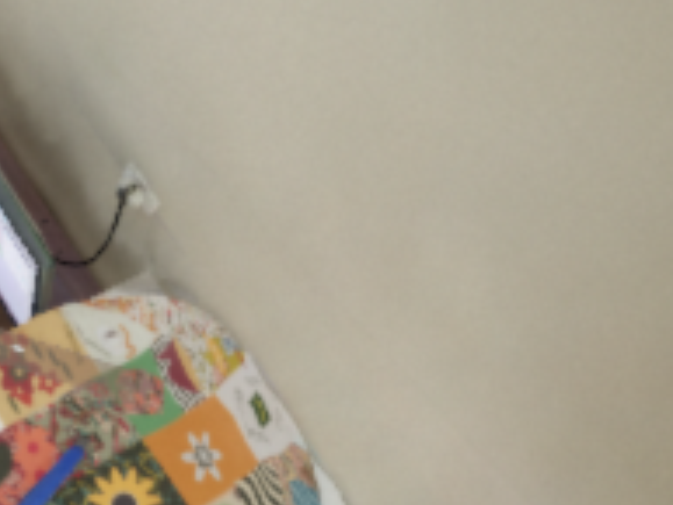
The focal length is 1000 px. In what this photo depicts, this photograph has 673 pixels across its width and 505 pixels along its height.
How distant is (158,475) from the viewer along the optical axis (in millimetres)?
1352

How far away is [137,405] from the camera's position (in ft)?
4.539

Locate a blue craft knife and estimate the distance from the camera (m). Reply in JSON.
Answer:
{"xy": [57, 478], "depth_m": 1.289}

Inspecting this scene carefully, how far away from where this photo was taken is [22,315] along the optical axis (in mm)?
1496

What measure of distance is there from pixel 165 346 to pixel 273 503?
260 millimetres

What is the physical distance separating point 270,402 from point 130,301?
255 millimetres

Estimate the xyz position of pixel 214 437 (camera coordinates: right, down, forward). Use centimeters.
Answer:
(-17.2, 25.7, 139.5)

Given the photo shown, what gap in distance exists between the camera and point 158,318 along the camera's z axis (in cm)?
143.8

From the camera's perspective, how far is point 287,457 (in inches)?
54.32

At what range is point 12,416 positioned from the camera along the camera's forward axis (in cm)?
131.7

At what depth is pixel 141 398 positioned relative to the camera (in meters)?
1.389

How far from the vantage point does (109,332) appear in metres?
1.419

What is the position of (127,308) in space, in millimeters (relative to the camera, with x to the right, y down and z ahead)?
(-306, 83, 1439)

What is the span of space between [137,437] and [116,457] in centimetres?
4.2
